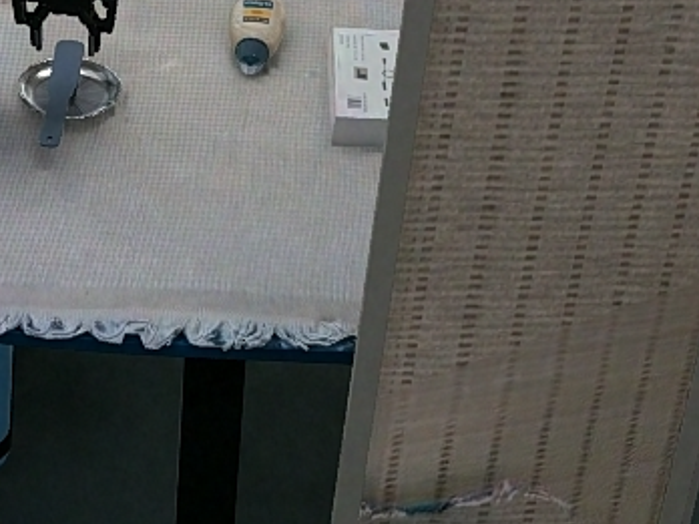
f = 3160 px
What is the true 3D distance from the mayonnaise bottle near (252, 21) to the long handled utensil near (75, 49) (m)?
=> 0.25
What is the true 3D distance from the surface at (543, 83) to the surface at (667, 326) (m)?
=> 0.40
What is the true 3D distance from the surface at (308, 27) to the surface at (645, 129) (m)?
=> 0.94
